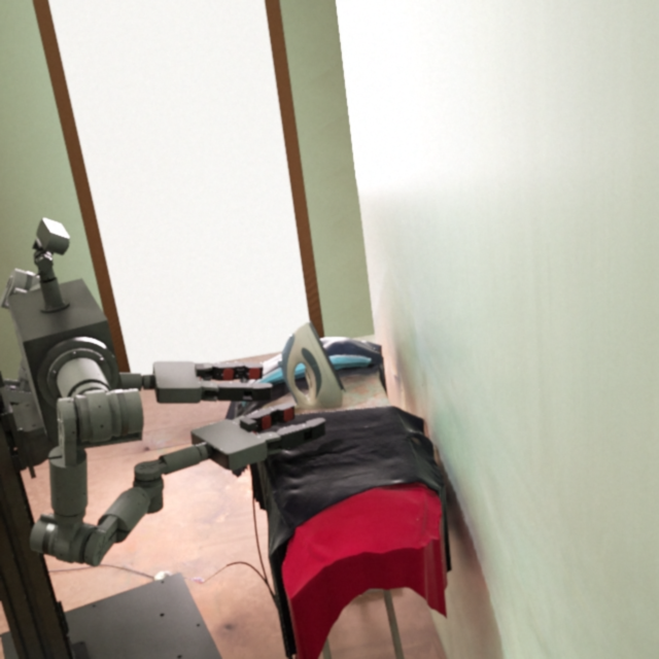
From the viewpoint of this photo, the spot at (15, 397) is 2.67 m away.
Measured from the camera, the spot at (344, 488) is 2.30 m away.
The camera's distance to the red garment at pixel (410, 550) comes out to 2.11 m.
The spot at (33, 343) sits 2.10 m from the camera.
